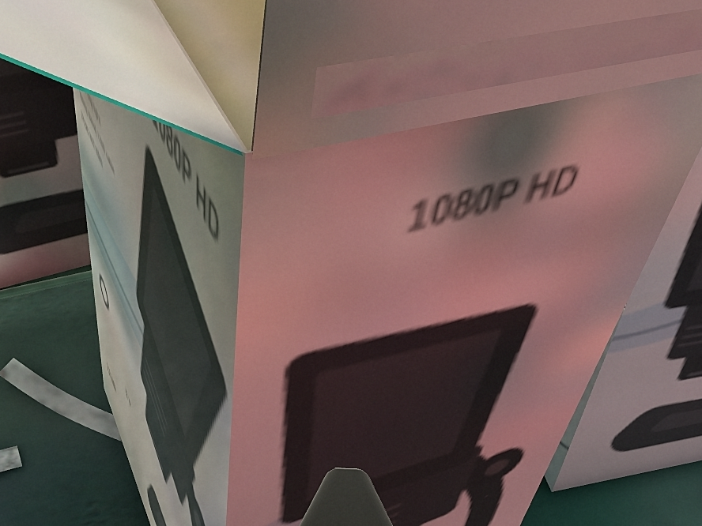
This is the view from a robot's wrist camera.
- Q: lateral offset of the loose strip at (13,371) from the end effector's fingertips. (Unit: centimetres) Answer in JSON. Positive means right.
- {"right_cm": -15.2}
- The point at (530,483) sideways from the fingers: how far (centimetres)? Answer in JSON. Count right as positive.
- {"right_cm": 5.7}
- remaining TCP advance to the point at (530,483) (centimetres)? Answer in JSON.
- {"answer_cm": 13.2}
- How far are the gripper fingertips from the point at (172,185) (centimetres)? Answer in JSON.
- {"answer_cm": 9.4}
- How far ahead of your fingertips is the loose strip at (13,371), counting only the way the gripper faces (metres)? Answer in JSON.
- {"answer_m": 0.232}
